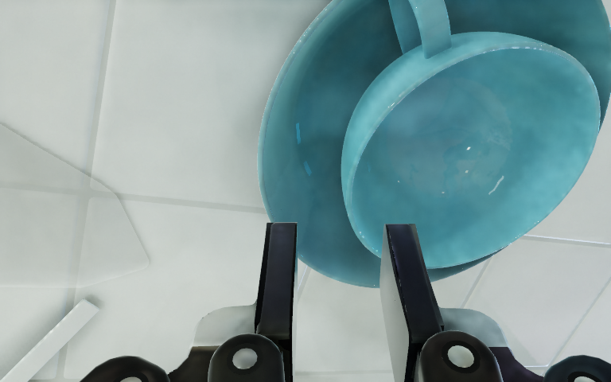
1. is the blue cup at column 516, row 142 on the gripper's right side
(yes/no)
Yes.
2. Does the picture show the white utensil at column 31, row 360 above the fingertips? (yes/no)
No.
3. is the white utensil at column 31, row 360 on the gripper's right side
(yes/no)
No.
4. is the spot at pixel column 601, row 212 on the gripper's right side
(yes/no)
Yes.
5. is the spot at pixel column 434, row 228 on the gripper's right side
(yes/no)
Yes.
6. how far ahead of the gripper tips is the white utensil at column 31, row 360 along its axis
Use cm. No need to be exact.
Approximately 6 centimetres.
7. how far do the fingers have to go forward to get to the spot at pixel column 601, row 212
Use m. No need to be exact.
Approximately 0.17 metres.
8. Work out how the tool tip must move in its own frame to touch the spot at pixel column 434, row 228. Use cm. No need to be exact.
Right: 5 centimetres, down: 6 centimetres and forward: 9 centimetres.
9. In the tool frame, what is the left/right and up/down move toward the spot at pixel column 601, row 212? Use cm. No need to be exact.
Right: 17 centimetres and down: 10 centimetres.
